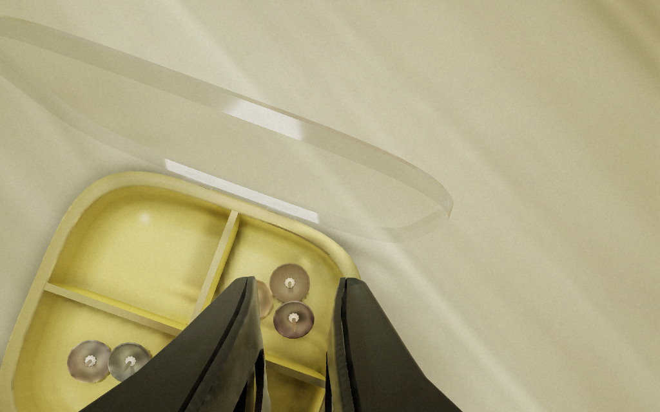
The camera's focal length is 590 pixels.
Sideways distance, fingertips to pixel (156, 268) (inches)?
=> Left: 1.5 inches.
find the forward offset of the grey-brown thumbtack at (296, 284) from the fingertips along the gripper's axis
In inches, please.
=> About 1.6 inches.
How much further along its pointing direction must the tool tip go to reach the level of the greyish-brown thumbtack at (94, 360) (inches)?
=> About 1.1 inches.
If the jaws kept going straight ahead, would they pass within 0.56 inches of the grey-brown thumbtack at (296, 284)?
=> Nope.
